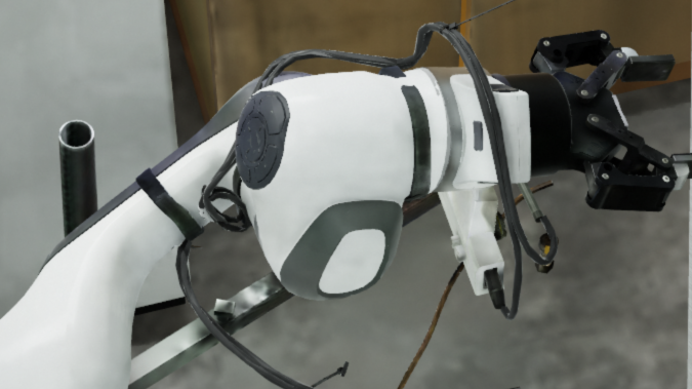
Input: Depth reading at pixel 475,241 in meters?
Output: 3.66 metres
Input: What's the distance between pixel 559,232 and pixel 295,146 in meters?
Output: 2.17 metres
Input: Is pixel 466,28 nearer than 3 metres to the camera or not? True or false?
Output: False
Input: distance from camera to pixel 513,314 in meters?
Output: 3.62 metres
